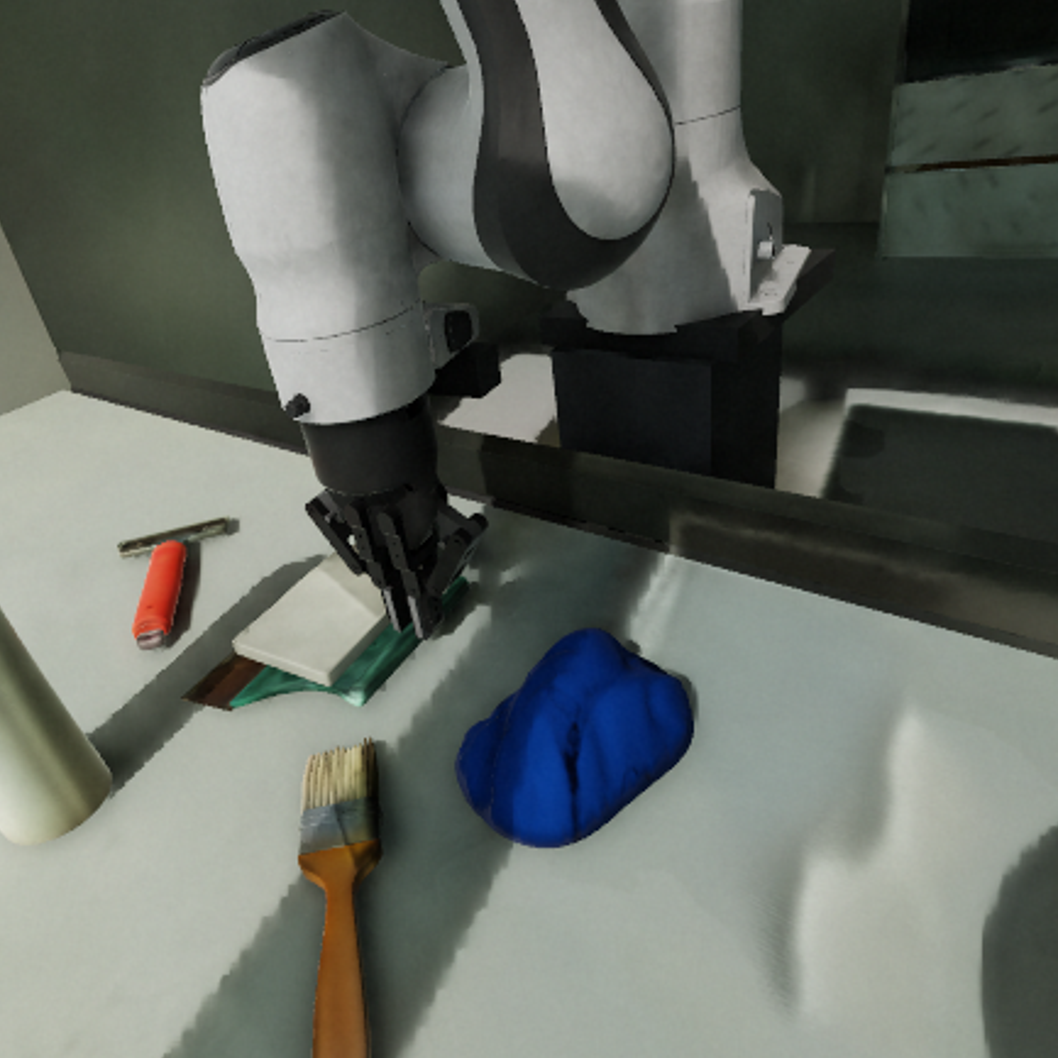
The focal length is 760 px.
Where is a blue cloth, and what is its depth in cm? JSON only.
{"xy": [612, 724], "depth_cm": 37.3}
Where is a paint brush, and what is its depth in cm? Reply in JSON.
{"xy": [355, 846], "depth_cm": 37.5}
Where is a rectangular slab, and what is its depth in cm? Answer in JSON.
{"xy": [301, 621], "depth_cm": 53.0}
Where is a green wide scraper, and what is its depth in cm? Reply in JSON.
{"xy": [235, 682], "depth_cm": 51.0}
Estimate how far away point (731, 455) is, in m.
0.622
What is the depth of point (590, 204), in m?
0.310
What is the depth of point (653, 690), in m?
0.392
